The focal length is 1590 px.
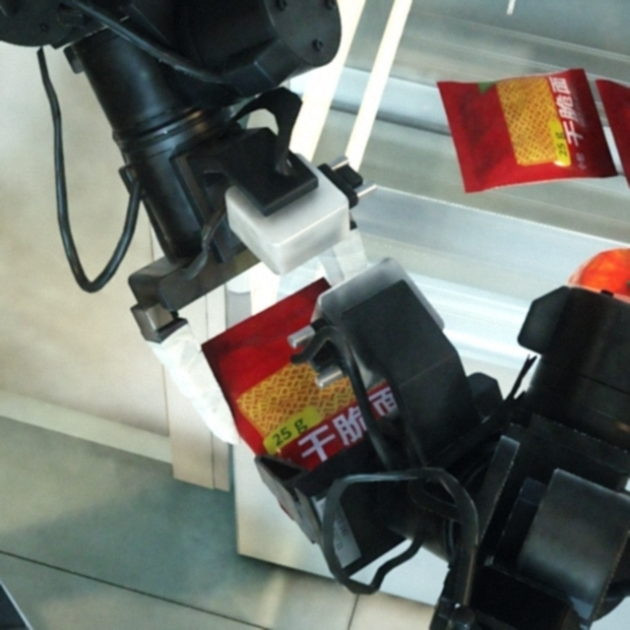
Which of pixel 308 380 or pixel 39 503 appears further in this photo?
pixel 39 503

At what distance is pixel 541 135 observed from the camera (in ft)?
3.45

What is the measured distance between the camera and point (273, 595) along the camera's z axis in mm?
1803

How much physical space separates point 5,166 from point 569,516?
0.97m

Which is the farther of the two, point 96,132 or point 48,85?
point 96,132

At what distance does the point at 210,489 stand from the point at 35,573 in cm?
22.2

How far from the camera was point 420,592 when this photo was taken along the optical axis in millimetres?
1756

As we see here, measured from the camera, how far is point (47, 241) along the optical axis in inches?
59.23

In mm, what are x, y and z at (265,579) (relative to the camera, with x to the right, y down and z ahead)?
(-57, 301, 1813)

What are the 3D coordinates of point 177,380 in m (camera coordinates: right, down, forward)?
(-0.068, 0.032, 0.783)

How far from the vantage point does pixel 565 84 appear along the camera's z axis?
3.560 ft

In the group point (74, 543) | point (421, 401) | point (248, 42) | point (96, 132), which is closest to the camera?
point (421, 401)

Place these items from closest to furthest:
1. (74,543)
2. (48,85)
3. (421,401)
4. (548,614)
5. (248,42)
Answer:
(548,614), (421,401), (248,42), (48,85), (74,543)

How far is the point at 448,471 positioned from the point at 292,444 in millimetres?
133

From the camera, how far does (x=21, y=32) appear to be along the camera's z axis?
718 mm

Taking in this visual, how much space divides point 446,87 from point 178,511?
2.931 feet

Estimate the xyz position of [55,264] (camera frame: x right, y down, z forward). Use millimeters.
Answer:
(-250, -49, 1536)

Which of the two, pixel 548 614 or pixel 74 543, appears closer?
pixel 548 614

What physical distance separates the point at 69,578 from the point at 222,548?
0.18 metres

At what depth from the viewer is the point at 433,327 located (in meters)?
0.66

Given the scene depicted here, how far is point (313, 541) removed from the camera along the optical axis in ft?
2.38

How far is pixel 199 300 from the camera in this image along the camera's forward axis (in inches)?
59.62

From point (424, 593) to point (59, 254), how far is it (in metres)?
0.57
